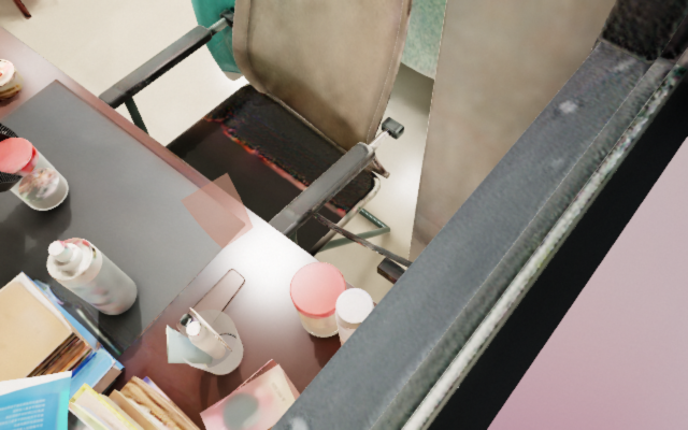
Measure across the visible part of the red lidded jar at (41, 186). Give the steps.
True size ~ 7.0 cm
Edge pixels: (27, 204), (55, 170)
Apparent size = sqrt((55 - 27)**2 + (204 - 170)**2) = 44 px
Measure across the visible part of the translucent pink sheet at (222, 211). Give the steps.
True size ~ 6.7 cm
Edge pixels: (200, 225), (241, 200)
Apparent size = sqrt((241 - 200)**2 + (225 - 200)**2) = 48 px
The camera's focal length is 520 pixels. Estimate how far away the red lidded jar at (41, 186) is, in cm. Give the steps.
Distance from the camera = focal length * true size / apparent size = 520 * 7.0 / 44 = 82.7 cm
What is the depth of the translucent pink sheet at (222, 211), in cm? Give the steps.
Distance from the camera = focal length * true size / apparent size = 520 * 6.7 / 48 = 72.6 cm
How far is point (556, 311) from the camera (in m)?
0.343
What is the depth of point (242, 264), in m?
0.801
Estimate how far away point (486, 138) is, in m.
0.696
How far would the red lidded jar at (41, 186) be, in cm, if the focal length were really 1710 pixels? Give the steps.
Distance from the camera = focal length * true size / apparent size = 1710 * 7.0 / 44 = 272.0 cm
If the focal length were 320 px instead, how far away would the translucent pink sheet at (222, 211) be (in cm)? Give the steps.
Distance from the camera = focal length * true size / apparent size = 320 * 6.7 / 48 = 44.7 cm
